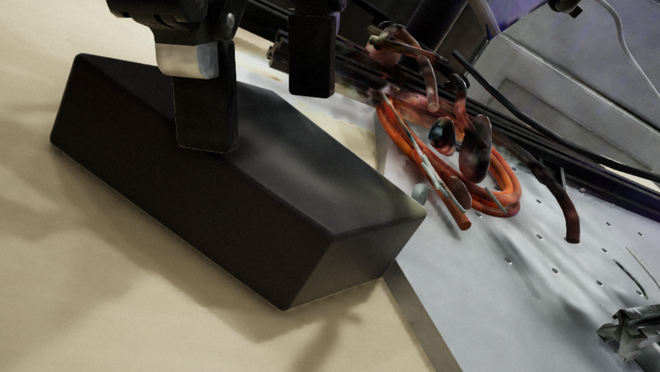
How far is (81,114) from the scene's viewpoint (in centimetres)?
24.7

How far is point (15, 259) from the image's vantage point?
0.207 meters

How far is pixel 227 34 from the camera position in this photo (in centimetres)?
19.7

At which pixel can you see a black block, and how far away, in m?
[318,234], 0.228 m

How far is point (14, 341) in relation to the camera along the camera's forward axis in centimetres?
18.5

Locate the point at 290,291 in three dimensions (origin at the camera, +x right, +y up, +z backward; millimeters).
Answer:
(-16, -41, -242)

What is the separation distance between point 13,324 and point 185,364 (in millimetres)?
54

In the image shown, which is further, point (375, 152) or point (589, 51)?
point (589, 51)

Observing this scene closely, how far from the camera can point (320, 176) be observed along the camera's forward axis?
257mm

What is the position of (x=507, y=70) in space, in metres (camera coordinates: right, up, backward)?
(0.316, 0.207, -1.113)

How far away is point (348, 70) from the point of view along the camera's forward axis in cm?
41.6

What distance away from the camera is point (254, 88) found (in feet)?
0.957

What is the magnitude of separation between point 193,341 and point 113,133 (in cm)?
8.8

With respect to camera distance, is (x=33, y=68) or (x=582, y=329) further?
(x=582, y=329)

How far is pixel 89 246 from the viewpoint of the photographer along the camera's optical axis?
0.228m

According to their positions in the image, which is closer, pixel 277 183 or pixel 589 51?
pixel 277 183

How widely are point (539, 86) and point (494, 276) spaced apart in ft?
2.805

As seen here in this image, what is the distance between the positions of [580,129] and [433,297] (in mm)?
939
